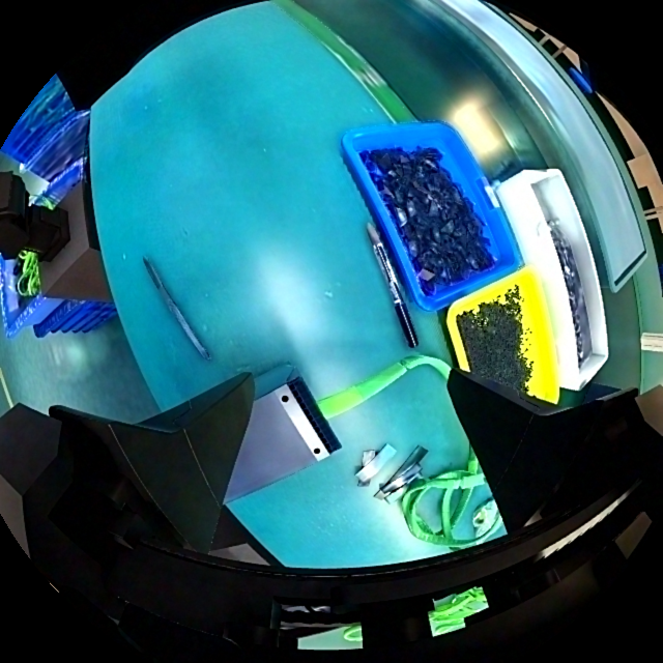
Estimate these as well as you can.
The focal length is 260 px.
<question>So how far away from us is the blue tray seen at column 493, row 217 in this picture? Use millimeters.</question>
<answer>277</answer>
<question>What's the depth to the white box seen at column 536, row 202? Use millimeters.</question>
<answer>239</answer>
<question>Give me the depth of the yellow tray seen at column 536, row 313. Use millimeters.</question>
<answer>300</answer>
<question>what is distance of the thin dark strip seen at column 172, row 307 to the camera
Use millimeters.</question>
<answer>251</answer>
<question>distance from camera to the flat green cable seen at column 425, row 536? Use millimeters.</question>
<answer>267</answer>
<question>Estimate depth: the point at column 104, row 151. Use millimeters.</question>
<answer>225</answer>
